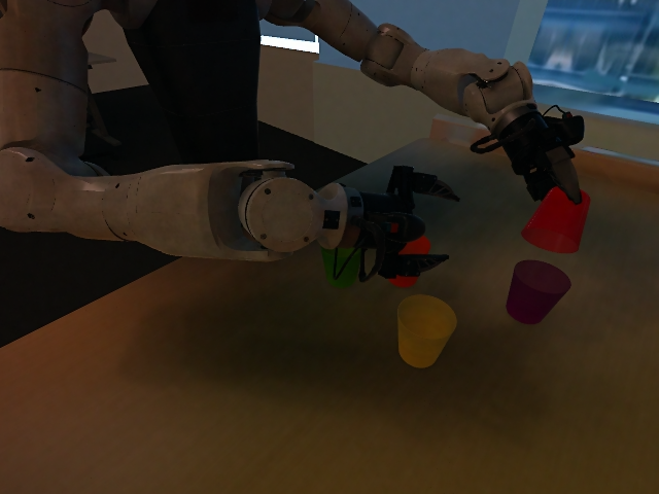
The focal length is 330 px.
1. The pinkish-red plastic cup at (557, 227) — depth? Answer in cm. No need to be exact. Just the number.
47
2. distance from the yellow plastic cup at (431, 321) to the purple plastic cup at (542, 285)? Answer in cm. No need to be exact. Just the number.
21
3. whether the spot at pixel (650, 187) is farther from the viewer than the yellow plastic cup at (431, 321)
Yes.
